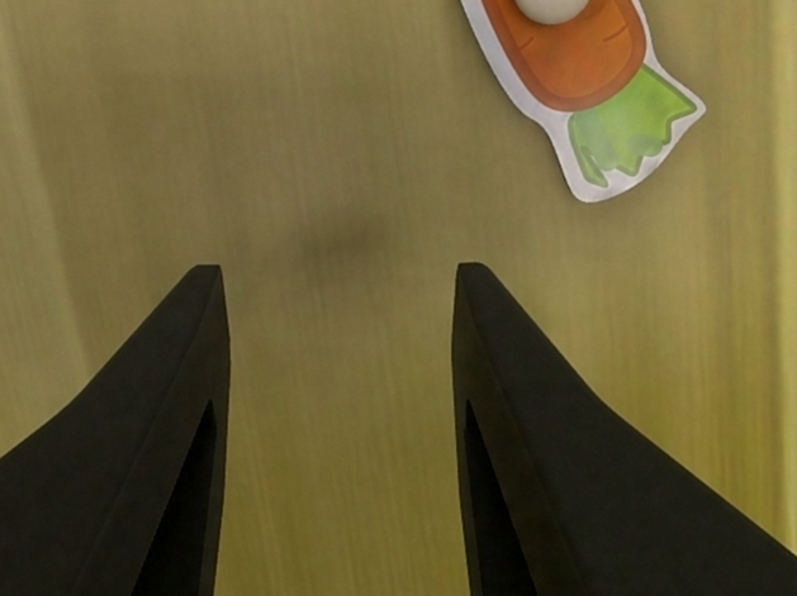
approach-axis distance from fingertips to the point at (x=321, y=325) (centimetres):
6.5
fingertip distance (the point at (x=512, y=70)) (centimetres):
8.9
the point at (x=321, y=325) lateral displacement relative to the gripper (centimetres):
0.4 to the left
